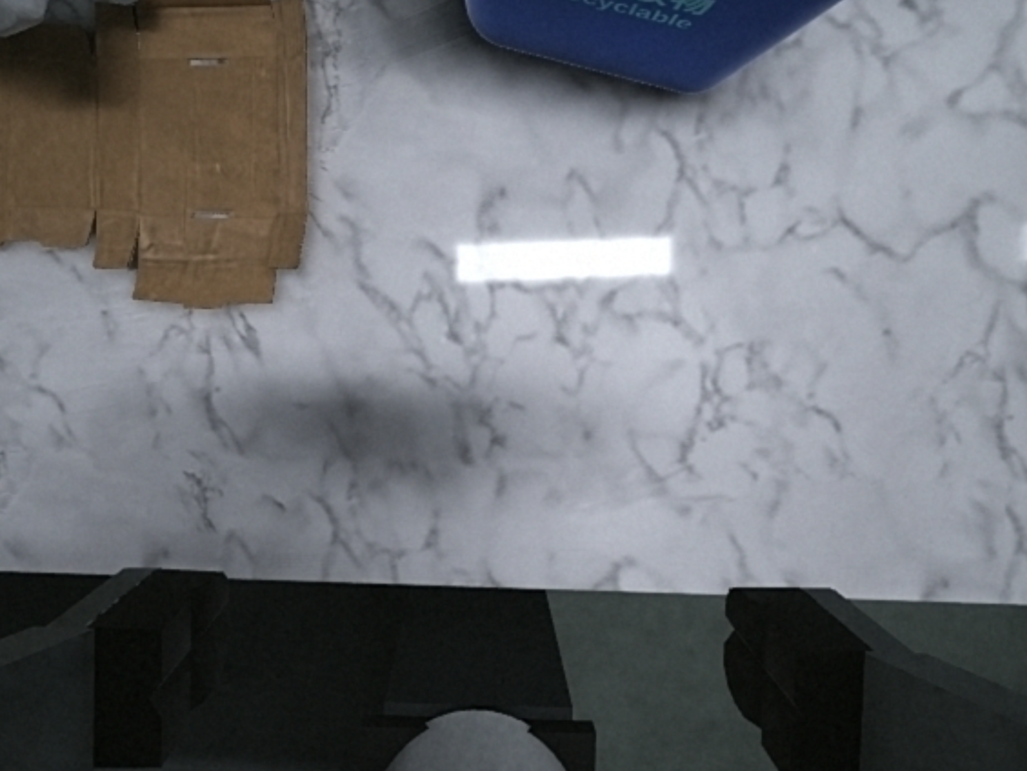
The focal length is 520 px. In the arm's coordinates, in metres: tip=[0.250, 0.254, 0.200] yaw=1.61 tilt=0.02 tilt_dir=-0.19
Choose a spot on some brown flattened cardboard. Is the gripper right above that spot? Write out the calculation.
Brown flattened cardboard: at (100, 124)
Spot straight below the gripper: (476, 364)
Error right in the picture: about -0.267 m
Error up in the picture: about 0.164 m
Picture right, in the arm's axes = (cos(yaw), sin(yaw)) = (cos(1.61), sin(1.61)) = (-0.039, 0.999)
Picture up, in the arm's axes = (-sin(yaw), cos(yaw)) = (-0.999, -0.039)
Move = error right * picture right + error up * picture up = -0.267 * (-0.039, 0.999) + 0.164 * (-0.999, -0.039) = (-0.153, -0.273) m
Goal = tip + move = (0.250, 0.254) + (-0.153, -0.273) = (0.097, -0.019) m
Distance to move = sqrt((-0.153)^2 + (-0.273)^2) = 0.313 m
Lined up (within 0.02 m)? 0.313 >= 0.02, so no
